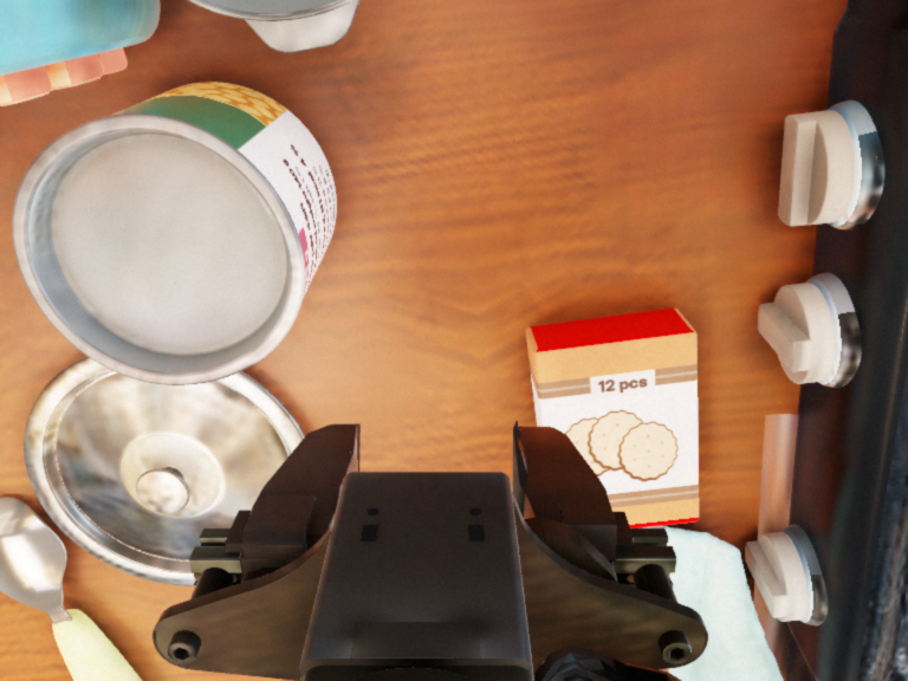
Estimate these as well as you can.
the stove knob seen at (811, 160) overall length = 3 centimetres.
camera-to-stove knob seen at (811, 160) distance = 20 centimetres.
